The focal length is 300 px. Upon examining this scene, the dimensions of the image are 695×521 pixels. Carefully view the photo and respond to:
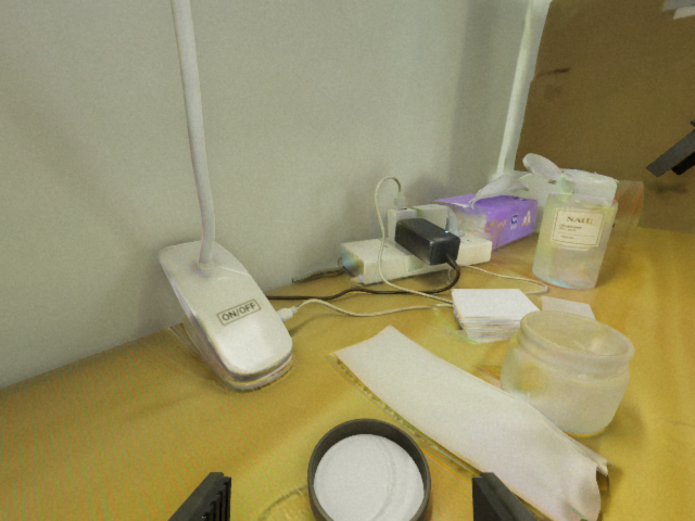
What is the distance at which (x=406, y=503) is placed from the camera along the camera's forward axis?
12.4 centimetres

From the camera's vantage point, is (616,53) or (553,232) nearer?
(553,232)

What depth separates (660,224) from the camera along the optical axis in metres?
0.54

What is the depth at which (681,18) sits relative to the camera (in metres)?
0.48

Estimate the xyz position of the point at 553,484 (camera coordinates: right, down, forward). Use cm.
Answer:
(8.3, 9.1, 12.3)

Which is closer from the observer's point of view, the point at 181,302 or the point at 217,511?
the point at 217,511

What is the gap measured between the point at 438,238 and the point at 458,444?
19.4 cm

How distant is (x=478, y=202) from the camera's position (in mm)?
450

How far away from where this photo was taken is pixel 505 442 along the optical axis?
0.444 feet

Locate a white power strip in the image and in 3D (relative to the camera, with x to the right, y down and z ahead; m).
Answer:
[359, 258], at (0.013, -0.002, 0.324)

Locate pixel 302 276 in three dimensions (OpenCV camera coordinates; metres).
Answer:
(-0.050, 0.017, 0.336)

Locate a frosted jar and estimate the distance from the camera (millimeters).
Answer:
(578, 401), 147 millimeters

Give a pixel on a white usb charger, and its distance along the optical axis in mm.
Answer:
(404, 213), 352 mm

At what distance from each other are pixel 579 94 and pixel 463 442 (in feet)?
2.37

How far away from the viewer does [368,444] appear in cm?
14.9

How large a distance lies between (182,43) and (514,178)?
0.47 metres

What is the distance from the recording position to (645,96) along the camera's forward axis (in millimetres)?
527

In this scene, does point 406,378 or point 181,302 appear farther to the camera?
point 181,302

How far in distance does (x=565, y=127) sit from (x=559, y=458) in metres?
0.70

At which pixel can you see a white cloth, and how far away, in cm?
(380,360), 20.0 cm

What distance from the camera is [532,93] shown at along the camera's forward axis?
25.41 inches
